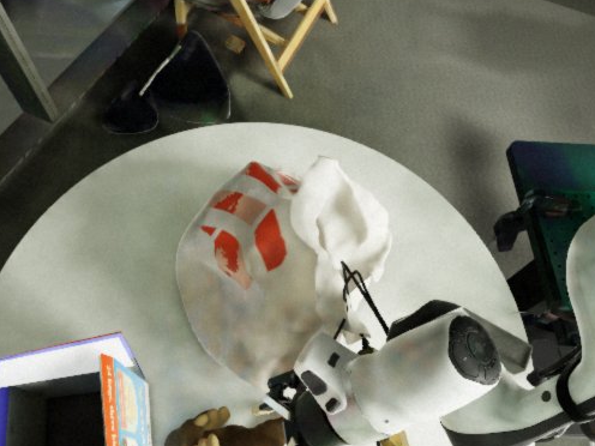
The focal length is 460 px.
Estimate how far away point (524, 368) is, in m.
0.733
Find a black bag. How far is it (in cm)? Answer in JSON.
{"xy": [199, 84], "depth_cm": 217.8}
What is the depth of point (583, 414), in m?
0.424
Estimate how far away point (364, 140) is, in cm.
234.7
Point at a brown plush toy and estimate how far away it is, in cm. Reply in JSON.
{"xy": [263, 439], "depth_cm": 60.5}
